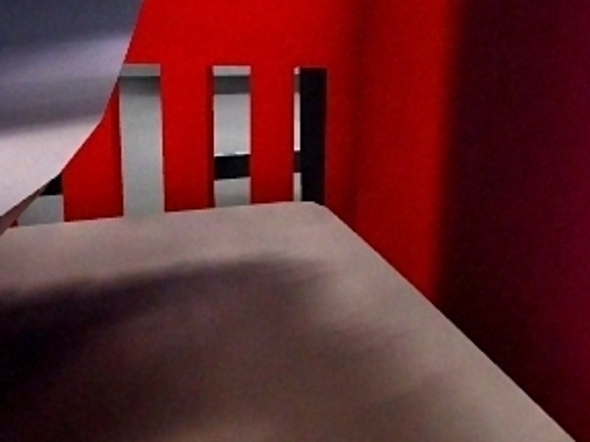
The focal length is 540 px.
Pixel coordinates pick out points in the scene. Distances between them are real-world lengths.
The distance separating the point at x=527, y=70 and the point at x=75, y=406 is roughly 7.8 cm.
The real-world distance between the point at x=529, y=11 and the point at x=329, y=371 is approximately 6.3 cm.
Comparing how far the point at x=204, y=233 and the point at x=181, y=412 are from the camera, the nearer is the point at x=181, y=412.
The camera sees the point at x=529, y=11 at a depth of 7.9 cm.
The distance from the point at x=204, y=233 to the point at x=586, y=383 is 8.1 cm.
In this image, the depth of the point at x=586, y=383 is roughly 7.4 cm.
